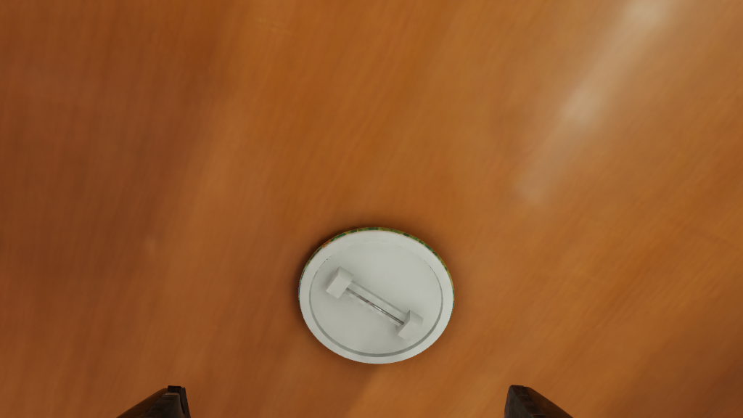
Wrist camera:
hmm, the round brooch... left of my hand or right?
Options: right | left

right

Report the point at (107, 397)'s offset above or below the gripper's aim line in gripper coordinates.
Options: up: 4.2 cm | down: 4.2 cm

down: 4.2 cm

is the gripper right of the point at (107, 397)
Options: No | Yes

Yes

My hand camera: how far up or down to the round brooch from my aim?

up: 0.4 cm

